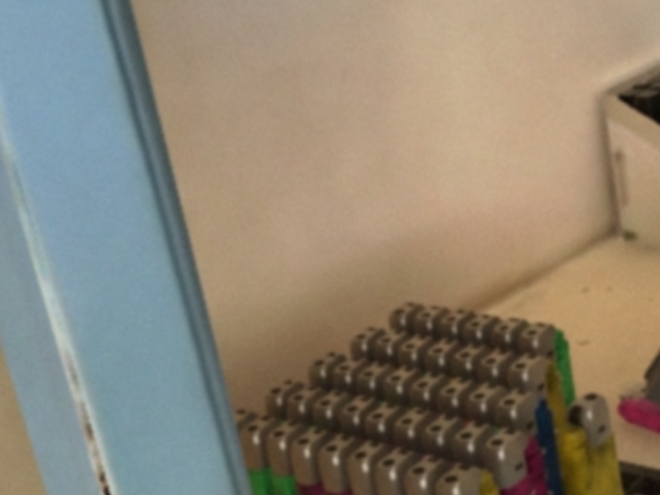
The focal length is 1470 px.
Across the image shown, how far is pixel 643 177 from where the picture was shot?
2.736 ft

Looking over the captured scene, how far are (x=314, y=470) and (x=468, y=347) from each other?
88 millimetres

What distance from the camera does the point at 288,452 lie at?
21.04 inches

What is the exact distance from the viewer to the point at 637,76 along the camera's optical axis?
33.42 inches

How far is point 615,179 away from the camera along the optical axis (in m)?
0.850

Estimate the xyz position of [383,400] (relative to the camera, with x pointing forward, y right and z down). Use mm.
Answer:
(571, 21, 60)

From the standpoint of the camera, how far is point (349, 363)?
584mm

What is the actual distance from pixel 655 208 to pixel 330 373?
1.043 ft

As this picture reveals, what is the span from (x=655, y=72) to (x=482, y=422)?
39.0 cm

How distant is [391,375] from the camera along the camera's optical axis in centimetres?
56.6

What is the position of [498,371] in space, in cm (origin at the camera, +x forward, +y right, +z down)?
(55.7, 6.4, 4.7)

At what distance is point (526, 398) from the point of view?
0.527 m

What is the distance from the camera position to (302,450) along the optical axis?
52.4cm

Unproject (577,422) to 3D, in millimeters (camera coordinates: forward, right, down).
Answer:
(510, 86, 61)

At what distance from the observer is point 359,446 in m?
0.524

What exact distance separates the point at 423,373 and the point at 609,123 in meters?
0.313

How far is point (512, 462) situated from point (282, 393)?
0.356ft
